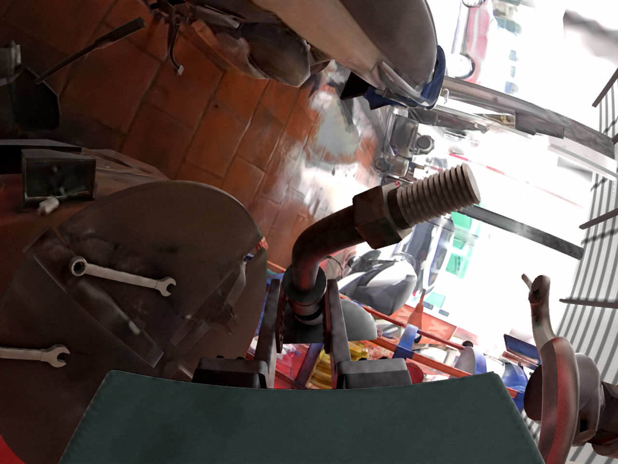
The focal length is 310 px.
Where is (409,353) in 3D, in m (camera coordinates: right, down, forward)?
(0.407, 0.493, 1.146)

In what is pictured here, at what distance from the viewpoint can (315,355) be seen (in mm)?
1314

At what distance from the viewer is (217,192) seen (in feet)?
1.360

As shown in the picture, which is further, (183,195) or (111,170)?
(111,170)

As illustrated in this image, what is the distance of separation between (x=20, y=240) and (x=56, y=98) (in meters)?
0.268

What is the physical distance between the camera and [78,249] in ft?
0.824

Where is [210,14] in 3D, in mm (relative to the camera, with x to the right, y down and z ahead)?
(-271, -596, 673)

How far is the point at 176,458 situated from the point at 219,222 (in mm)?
395

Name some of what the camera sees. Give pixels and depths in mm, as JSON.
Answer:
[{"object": "blue cloth", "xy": [388, 96], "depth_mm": 816}, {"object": "silver wrench", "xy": [97, 270], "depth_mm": 272}]

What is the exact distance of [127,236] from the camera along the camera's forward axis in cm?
30.4

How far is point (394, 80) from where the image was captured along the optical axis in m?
0.736

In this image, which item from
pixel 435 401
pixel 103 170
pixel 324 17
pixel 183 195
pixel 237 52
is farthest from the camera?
pixel 237 52

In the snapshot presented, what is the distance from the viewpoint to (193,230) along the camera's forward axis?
0.398 meters

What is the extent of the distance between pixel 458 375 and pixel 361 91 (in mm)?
1192

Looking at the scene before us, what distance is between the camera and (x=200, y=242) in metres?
0.418

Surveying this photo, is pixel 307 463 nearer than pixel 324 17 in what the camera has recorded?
Yes

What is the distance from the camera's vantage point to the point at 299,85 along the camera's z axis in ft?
3.120

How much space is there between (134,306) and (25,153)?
30.1 centimetres
